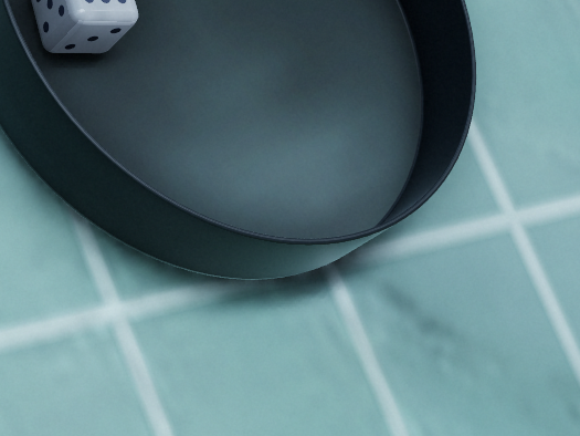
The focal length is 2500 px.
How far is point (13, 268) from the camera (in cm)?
34.3
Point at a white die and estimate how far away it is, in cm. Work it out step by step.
Position in the image: (92, 1)
Edges: (32, 3), (135, 3)
Span in pixels = 135 - 32 = 103 px
Physical span ≈ 1.5 cm
Depth = focal length · physical span / span in pixels = 2500 · 1.5 / 103 = 36.4 cm
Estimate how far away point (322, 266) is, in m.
0.369
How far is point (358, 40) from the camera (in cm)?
39.4
